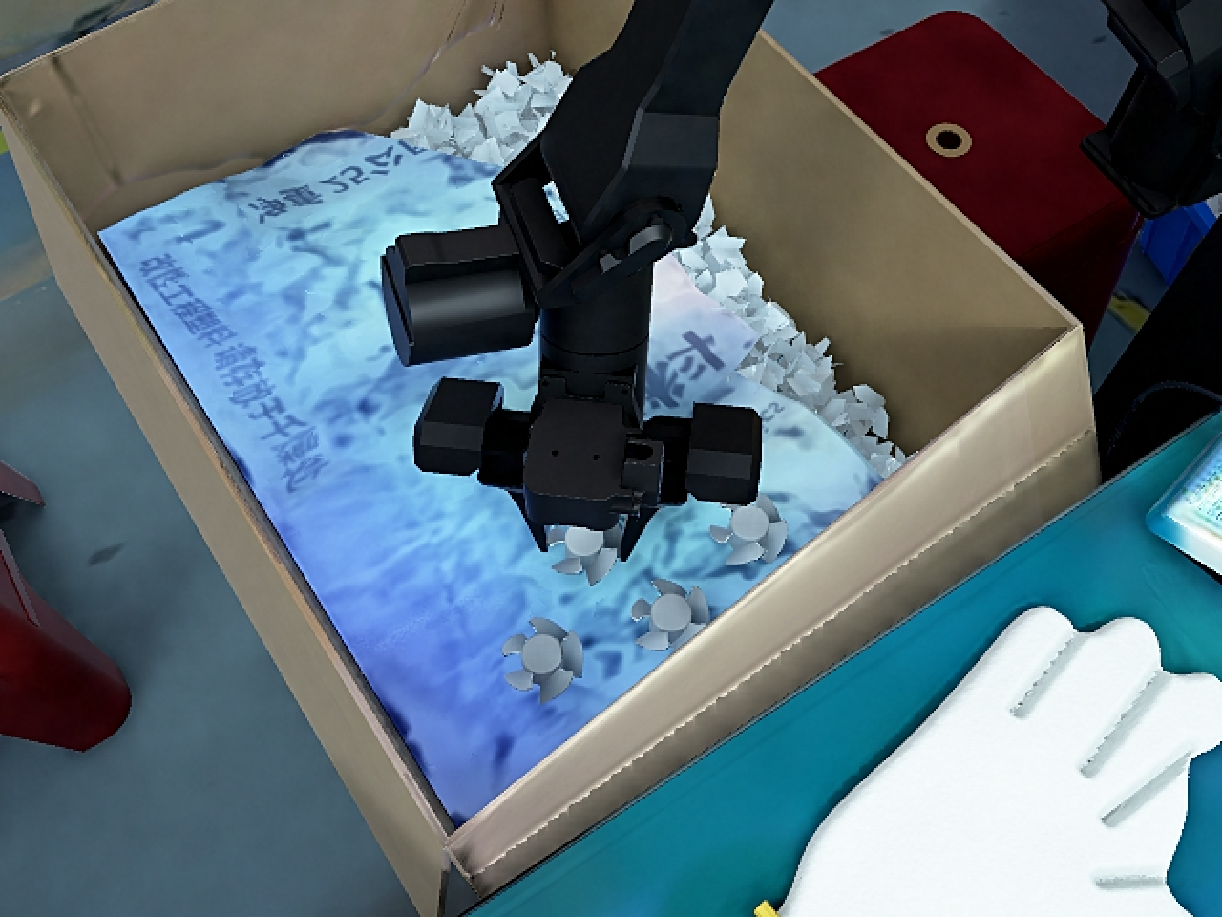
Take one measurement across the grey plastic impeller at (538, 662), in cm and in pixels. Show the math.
Actual size ≈ 4.5 cm
Edge pixels: (512, 687), (573, 632)
Size in pixels = √((573 - 512)² + (687 - 632)²) = 82 px
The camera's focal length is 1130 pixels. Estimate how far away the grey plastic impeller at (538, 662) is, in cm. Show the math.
Distance = focal length × actual size / size in pixels = 1130 × 4.5 / 82 = 62.0 cm
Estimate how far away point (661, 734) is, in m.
0.51
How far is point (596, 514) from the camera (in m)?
0.55
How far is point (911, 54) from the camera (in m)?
1.11
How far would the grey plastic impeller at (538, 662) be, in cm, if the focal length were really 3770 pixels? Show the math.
Distance = focal length × actual size / size in pixels = 3770 × 4.5 / 82 = 206.9 cm
